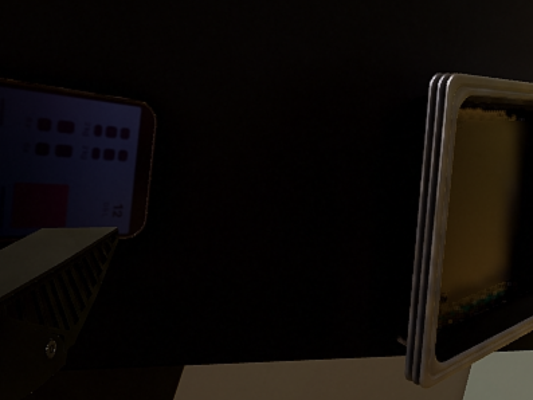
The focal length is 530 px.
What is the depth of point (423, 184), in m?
0.419
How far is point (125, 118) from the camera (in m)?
0.289
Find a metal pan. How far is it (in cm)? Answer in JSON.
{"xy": [497, 189], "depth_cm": 57.3}
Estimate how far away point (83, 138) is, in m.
0.276
